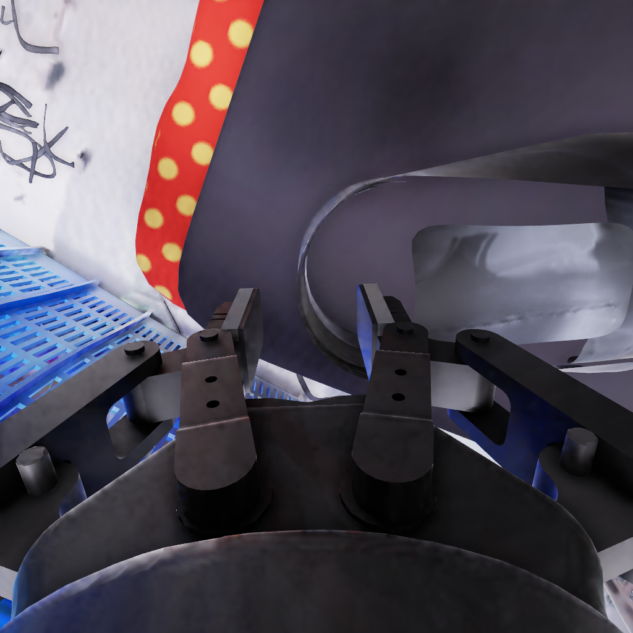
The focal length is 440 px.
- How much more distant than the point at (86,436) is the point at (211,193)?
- Around 14.2cm, I think.
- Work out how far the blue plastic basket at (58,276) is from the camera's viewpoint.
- Approximately 42.0cm.
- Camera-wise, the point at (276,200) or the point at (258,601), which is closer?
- Looks like the point at (258,601).
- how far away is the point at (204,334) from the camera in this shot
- Somewhere near 11.8cm.
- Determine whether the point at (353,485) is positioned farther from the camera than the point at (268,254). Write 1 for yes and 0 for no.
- 0
